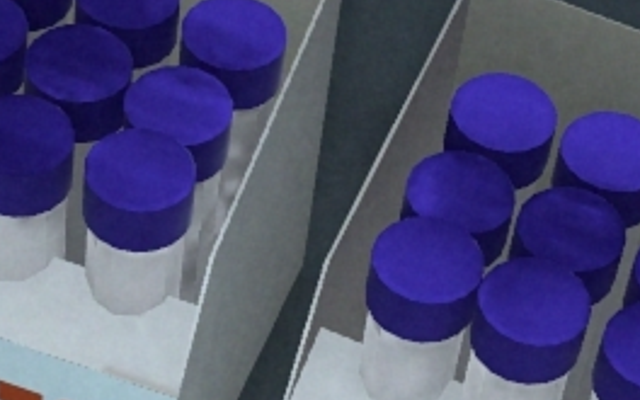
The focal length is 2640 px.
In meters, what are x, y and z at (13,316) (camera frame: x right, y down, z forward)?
(-0.090, 0.034, 0.781)

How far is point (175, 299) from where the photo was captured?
30.65 inches

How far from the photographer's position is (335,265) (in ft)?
2.50

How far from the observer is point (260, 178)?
787 millimetres

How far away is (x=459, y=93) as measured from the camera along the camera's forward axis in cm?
78.2

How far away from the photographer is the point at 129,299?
77.3cm

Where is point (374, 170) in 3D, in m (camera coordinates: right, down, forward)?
(0.016, -0.008, 0.766)

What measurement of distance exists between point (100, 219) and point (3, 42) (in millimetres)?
68

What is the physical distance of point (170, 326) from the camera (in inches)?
30.58

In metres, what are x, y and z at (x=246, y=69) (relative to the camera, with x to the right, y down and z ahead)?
(-0.022, -0.039, 0.786)

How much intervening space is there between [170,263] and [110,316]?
1.05 inches

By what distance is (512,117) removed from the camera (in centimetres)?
77.7

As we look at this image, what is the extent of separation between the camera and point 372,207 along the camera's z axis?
78.3 centimetres

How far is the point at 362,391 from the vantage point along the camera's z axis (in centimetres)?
77.0

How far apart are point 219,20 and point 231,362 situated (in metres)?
0.11
